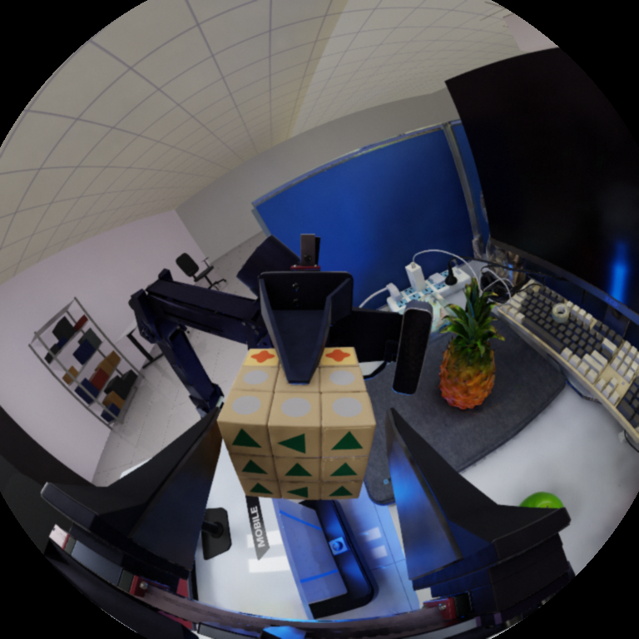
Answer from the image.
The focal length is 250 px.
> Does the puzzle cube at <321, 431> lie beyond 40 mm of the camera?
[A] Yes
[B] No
[A] Yes
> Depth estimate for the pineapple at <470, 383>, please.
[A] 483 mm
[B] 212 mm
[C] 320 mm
[C] 320 mm
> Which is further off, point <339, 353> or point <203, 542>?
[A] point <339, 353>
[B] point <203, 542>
[B] point <203, 542>
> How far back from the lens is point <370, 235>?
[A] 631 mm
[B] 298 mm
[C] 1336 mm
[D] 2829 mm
[A] 631 mm
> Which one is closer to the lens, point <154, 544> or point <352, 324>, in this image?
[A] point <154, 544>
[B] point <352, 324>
[A] point <154, 544>
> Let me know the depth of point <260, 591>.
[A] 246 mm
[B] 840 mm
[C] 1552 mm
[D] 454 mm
[A] 246 mm
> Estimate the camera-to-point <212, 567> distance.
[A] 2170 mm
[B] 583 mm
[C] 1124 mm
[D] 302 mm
[D] 302 mm
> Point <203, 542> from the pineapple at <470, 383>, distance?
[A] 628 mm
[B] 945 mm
[A] 628 mm
